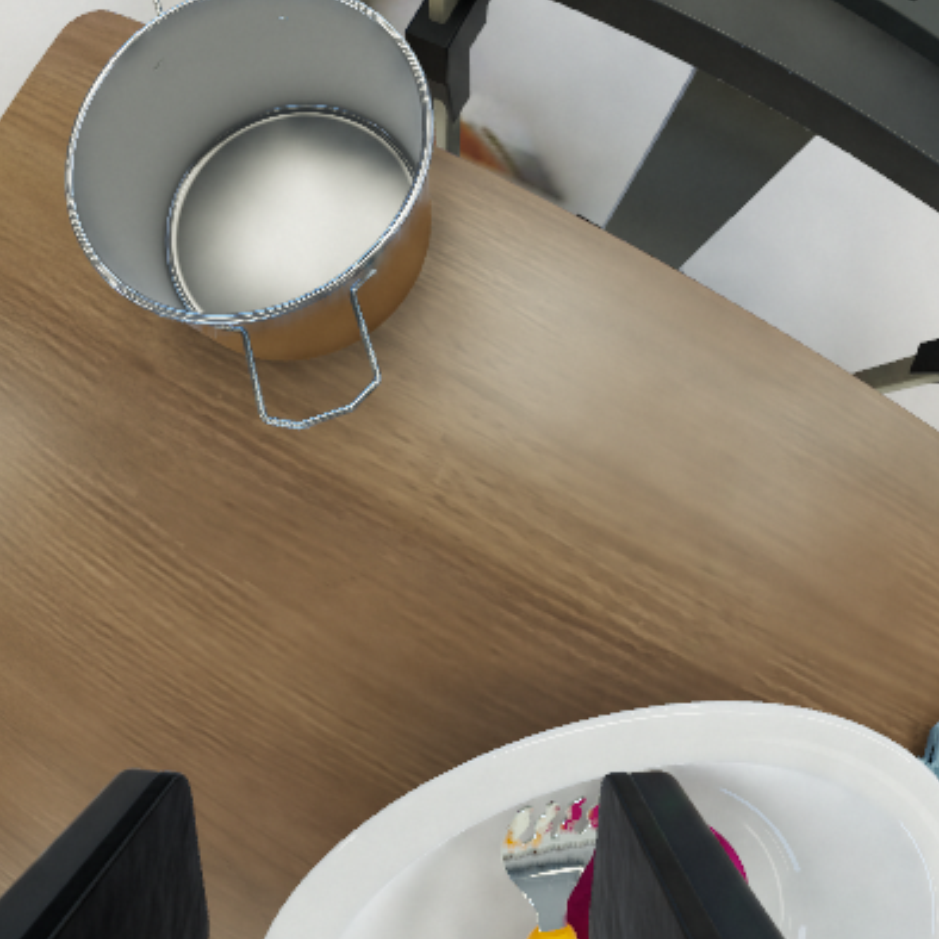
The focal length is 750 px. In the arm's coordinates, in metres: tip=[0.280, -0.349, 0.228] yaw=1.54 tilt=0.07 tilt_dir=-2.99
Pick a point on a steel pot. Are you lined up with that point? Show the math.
Steel pot: pixel (284, 237)
Going straight down, the gripper lands at: (432, 601)
Error right in the picture ≈ -0.046 m
Error up in the picture ≈ 0.112 m
Picture right, in the arm's axes = (cos(yaw), sin(yaw)) = (cos(1.54), sin(1.54)) = (0.031, 1.000)
Picture up, in the arm's axes = (-sin(yaw), cos(yaw)) = (-1.000, 0.031)
Move = error right × picture right + error up × picture up = -0.046 × (0.031, 1.000) + 0.112 × (-1.000, 0.031) = (-0.113, -0.043) m
Target = tip + move = (0.280, -0.349) + (-0.113, -0.043) = (0.167, -0.392) m
Distance to move = √((-0.113)² + (-0.043)²) = 0.121 m
Lined up (within 0.02 m)? 0.121 ≥ 0.02, so no
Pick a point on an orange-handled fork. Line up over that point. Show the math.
Orange-handled fork: pixel (556, 859)
Going straight down, the gripper lands at: (432, 601)
Error right in the picture ≈ 0.033 m
Error up in the picture ≈ -0.064 m
Picture right, in the arm's axes = (cos(yaw), sin(yaw)) = (cos(1.54), sin(1.54)) = (0.031, 1.000)
Picture up, in the arm's axes = (-sin(yaw), cos(yaw)) = (-1.000, 0.031)
Move = error right × picture right + error up × picture up = 0.033 × (0.031, 1.000) + (-0.064) × (-1.000, 0.031) = (0.065, 0.031) m
Target = tip + move = (0.280, -0.349) + (0.065, 0.031) = (0.345, -0.318) m
Distance to move = √(0.065² + 0.031²) = 0.072 m
Lined up to begin with (within 0.02 m)? 0.072 ≥ 0.02, so no
